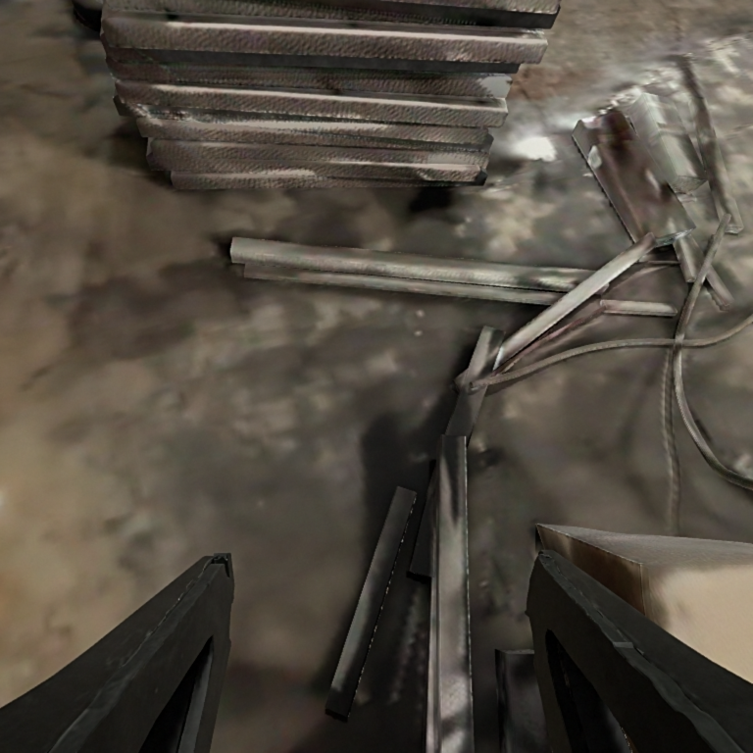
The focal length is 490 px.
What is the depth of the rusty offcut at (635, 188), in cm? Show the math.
True span ≈ 16.1 cm
Endpoints: (590, 117), (671, 243)
Span in pixels = √((671 - 590)² + (243 - 117)²) = 150 px
Depth = focal length · true span / span in pixels = 490 · 16.1 / 150 = 52.6 cm
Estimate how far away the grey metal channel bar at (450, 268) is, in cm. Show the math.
True span ≈ 31.0 cm
Endpoints: (230, 249), (583, 281)
Span in pixels = √((583 - 230)² + (281 - 249)²) = 354 px
Depth = focal length · true span / span in pixels = 490 · 31.0 / 354 = 42.9 cm
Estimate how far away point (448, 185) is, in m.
0.481
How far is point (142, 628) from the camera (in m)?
0.067
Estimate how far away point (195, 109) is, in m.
0.375
